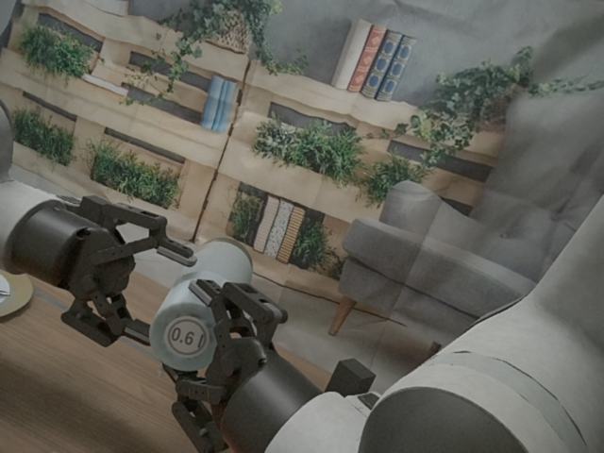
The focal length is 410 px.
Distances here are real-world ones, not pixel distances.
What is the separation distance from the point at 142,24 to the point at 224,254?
71.2 cm

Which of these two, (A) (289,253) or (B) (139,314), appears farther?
(A) (289,253)

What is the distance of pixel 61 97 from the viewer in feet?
3.216

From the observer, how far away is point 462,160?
30.54 inches

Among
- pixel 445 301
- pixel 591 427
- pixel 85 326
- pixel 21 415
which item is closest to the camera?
pixel 591 427

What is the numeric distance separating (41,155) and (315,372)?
870mm

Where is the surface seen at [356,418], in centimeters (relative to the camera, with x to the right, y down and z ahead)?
(3.6, 12.7, 27.1)

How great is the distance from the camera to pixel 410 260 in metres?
0.848

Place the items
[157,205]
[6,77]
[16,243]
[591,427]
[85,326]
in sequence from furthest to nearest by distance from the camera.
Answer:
[6,77] > [157,205] > [85,326] > [16,243] > [591,427]

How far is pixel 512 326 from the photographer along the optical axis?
0.804ft

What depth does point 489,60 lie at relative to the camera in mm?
781

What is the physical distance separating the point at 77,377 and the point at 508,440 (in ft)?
1.891

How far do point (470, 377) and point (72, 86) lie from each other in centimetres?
107.4

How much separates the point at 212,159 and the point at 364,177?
35.7 cm

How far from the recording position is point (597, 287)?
21.9 cm

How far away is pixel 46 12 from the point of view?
3.250ft

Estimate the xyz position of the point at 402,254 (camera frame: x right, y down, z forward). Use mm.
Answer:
(207, 57, 841)

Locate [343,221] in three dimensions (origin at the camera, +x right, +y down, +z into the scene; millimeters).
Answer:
(87, -11, 848)

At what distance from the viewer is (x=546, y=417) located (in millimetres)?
175

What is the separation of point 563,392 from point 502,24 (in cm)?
80.9

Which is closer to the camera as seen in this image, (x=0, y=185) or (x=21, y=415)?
(x=0, y=185)

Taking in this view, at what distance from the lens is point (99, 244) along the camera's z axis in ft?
1.363

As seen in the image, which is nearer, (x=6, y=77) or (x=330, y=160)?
(x=330, y=160)
